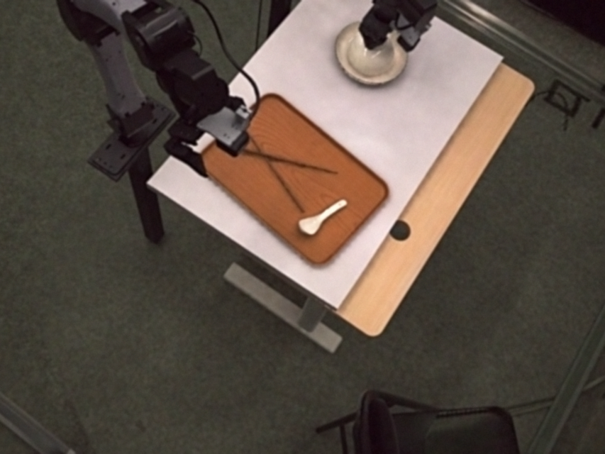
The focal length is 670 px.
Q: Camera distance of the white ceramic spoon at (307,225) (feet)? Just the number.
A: 4.8
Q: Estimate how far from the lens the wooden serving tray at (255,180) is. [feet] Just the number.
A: 4.9
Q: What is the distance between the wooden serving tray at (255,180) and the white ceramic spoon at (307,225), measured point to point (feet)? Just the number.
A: 0.5
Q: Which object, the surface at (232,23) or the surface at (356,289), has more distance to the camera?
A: surface at (232,23)
